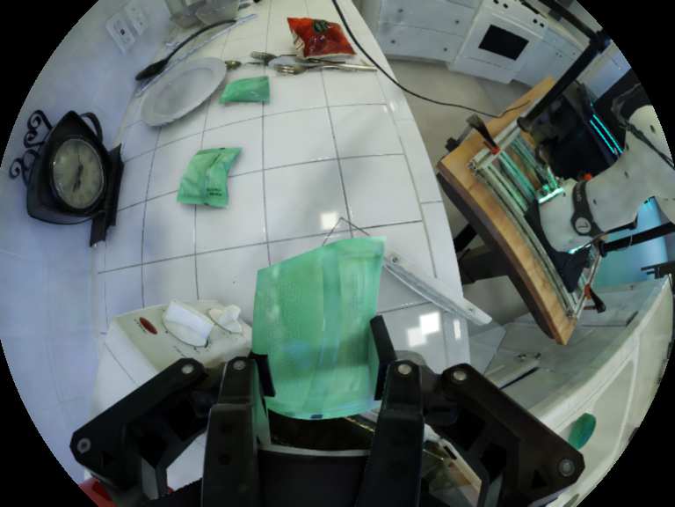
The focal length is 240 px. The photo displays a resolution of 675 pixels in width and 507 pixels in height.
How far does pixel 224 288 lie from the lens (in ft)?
0.964

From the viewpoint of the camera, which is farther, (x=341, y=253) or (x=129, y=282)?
(x=129, y=282)

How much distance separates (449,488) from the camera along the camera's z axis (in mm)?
147

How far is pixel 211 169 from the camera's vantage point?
299 mm

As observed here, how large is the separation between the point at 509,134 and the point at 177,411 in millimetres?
777

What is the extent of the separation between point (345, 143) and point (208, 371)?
1.136 feet

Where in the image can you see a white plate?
[196,76]

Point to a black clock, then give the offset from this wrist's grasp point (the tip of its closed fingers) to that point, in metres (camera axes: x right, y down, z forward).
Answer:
(83, 176), offset (-0.400, -0.162, 0.095)

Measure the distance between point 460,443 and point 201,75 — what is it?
63.6 cm

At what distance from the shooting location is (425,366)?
78 millimetres

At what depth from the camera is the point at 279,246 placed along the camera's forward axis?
1.007 ft

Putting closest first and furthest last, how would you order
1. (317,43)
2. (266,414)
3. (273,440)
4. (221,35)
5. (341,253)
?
(266,414), (341,253), (273,440), (317,43), (221,35)

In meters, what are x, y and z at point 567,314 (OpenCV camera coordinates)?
(0.620, 0.165, 0.420)

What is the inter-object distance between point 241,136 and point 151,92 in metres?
0.310

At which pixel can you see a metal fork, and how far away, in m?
[366, 68], 0.371 m

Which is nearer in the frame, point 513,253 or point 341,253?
point 341,253

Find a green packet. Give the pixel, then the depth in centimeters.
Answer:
(296, 299), 8.8 centimeters

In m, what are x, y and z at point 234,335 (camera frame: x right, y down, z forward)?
(-0.101, 0.080, 0.210)

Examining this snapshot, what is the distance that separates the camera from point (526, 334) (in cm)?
78.9

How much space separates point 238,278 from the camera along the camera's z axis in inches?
11.70

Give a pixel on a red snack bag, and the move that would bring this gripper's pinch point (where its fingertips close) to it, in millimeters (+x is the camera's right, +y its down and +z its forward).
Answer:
(325, 36), offset (-17, -441, 198)

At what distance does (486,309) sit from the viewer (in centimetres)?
120.5
